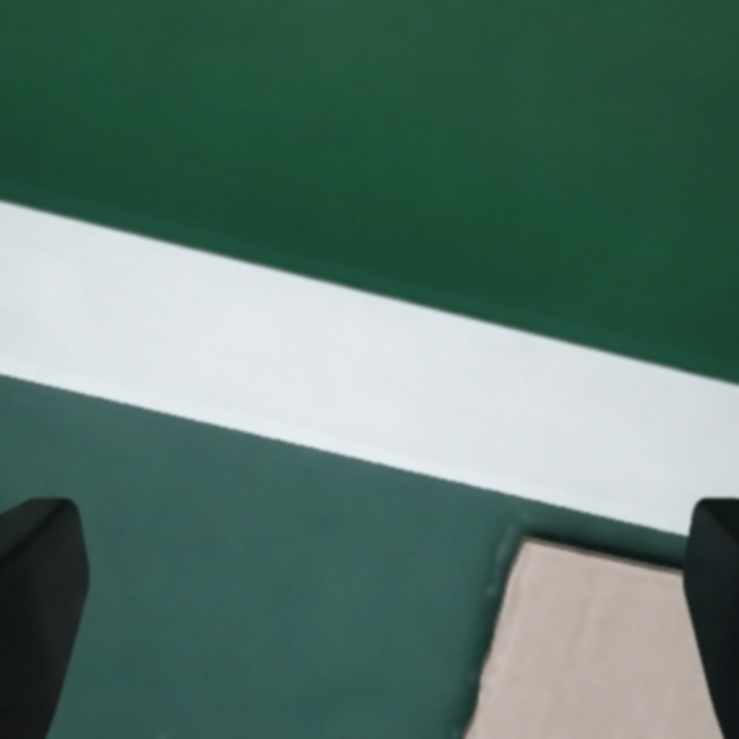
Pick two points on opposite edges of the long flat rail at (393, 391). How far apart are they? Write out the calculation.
Real size ~ 4.0 cm
Opposite edges: (376, 462), (416, 302)
Size in the image = sqrt((416 - 376)**2 + (462 - 302)**2) = 165 px
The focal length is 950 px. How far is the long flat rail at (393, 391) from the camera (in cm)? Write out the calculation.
Distance = focal length * real size / size in the image = 950 * 4.0 / 165 = 23.0 cm
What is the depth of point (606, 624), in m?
0.241
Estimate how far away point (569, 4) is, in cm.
19.8
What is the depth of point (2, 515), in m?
0.087
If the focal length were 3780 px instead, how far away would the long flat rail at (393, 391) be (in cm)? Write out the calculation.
Distance = focal length * real size / size in the image = 3780 * 4.0 / 165 = 91.6 cm
